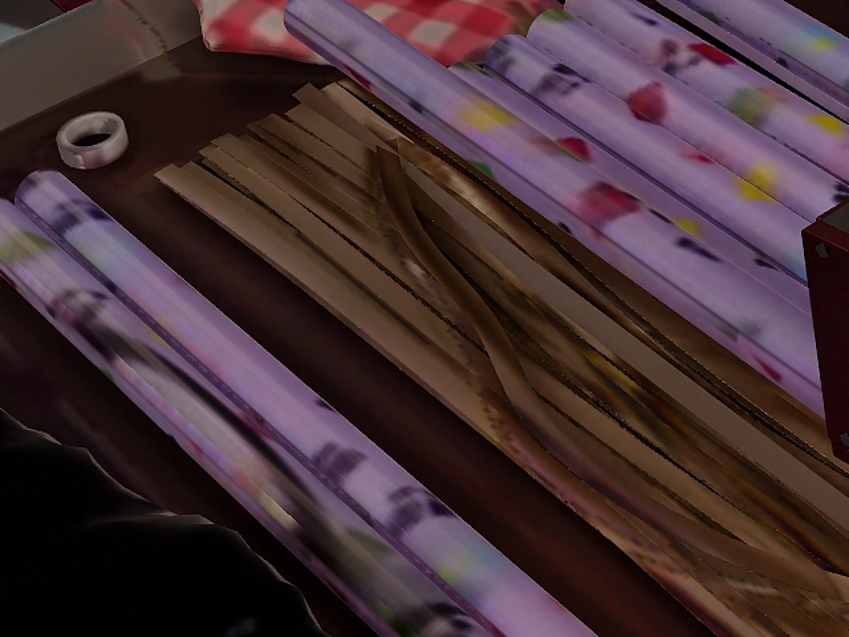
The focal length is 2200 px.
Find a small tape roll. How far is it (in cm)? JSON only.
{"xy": [74, 132], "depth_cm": 110.8}
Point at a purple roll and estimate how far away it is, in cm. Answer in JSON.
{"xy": [590, 214], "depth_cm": 86.7}
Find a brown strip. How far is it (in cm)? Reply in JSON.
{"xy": [316, 100], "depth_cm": 108.4}
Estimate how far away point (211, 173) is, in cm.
107.5
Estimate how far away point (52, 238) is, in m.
1.025
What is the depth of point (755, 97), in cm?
100.5
